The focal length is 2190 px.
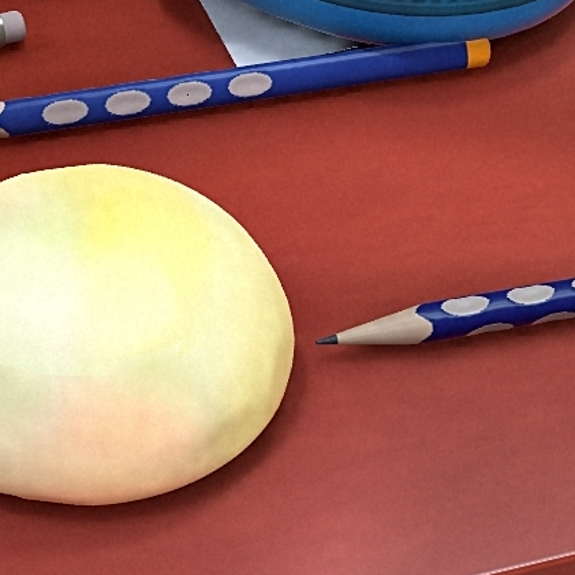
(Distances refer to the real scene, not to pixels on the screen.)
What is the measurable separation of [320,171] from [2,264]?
0.328ft

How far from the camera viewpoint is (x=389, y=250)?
43.9 cm

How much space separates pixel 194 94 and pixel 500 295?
8.8 centimetres

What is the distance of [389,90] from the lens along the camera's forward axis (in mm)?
480

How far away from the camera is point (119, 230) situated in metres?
0.382

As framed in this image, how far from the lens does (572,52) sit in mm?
495

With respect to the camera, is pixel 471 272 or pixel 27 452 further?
pixel 471 272

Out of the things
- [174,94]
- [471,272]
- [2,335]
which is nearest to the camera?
[2,335]

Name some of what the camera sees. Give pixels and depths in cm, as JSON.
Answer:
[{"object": "blue pencil", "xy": [324, 68], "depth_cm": 47.4}]

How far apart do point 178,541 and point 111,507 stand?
1.4 cm

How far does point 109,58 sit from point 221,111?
31 millimetres

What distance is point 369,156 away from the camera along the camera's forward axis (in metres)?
0.462

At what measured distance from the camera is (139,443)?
14.68 inches

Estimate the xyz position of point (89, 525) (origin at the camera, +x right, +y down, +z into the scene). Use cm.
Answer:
(-3.4, 4.1, 38.0)

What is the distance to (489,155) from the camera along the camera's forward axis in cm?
46.5

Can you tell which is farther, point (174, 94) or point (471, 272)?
point (174, 94)

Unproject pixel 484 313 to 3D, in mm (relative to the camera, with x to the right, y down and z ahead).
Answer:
(37, 5, 416)

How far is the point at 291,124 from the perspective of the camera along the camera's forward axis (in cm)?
46.9
